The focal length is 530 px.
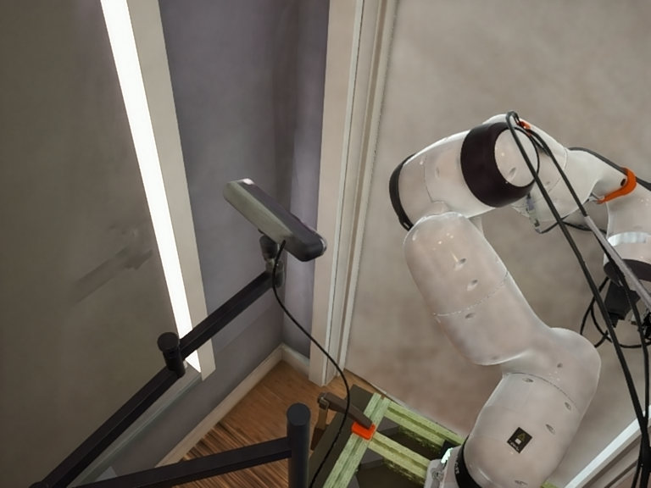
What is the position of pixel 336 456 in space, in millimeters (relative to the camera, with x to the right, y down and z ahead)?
(22, 416, 1044)

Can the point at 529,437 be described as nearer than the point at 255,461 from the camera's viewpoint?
Yes

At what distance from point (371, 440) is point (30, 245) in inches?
27.81

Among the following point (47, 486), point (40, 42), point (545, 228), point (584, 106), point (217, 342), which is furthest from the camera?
point (217, 342)

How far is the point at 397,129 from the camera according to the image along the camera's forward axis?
3.921 ft

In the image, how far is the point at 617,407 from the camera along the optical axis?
134.1 cm

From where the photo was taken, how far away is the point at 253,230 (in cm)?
138.8

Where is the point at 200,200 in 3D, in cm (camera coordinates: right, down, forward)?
(-26.8, -9.4, 114.1)

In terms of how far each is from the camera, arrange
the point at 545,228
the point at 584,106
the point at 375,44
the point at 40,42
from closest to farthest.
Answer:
the point at 40,42
the point at 584,106
the point at 375,44
the point at 545,228

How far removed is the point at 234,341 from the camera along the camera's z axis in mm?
1637

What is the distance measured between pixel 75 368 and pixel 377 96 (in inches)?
33.54

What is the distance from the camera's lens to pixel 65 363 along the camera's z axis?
3.510ft

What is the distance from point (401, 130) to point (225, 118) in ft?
1.275

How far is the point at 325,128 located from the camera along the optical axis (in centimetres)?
116.5

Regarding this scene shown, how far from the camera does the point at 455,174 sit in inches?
25.22

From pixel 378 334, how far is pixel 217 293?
1.920ft

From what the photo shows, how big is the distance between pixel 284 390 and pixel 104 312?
978 millimetres

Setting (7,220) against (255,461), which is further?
(7,220)

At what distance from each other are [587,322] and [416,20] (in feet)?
2.546

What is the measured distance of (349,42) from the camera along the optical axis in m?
0.999

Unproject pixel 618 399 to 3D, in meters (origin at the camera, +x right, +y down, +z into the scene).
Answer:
(0.728, 0.387, 1.324)

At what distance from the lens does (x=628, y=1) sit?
2.666ft

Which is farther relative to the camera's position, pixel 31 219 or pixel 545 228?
pixel 545 228
